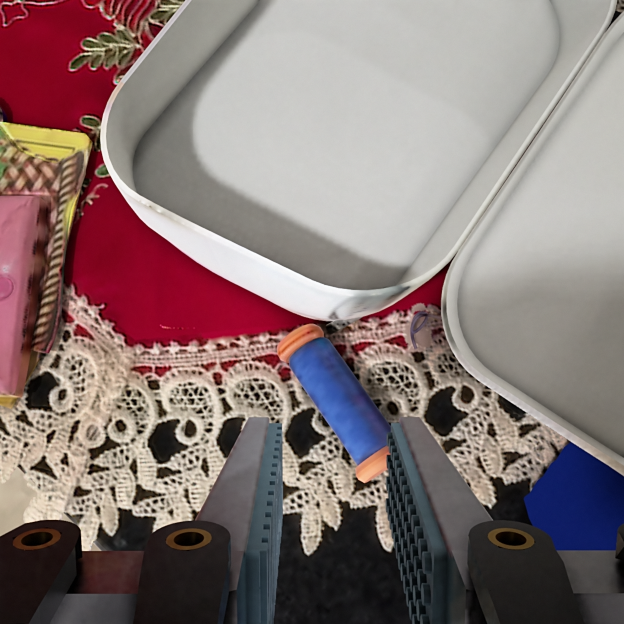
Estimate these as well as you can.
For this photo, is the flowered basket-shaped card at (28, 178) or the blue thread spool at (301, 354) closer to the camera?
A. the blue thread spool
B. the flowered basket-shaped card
A
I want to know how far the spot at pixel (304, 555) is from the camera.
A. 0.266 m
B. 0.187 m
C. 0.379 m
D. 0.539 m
A
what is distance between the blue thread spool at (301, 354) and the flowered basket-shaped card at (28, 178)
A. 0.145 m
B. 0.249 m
A
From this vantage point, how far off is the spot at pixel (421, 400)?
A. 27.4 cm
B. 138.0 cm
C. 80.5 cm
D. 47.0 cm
A
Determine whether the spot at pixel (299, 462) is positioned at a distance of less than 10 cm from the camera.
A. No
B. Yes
A
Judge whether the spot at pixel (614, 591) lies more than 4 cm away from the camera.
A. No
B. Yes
B
